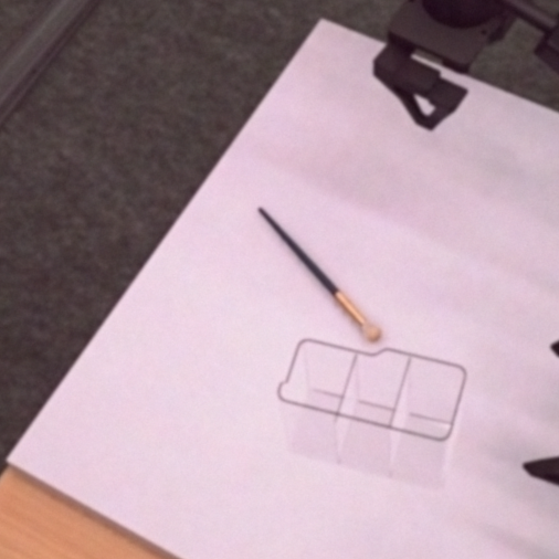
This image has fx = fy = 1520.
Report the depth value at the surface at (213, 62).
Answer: ~2.17 metres
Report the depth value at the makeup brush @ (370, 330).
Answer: ~1.20 metres
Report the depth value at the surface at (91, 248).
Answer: ~2.03 metres
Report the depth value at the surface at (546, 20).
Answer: ~1.02 metres
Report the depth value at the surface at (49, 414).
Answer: ~1.20 metres
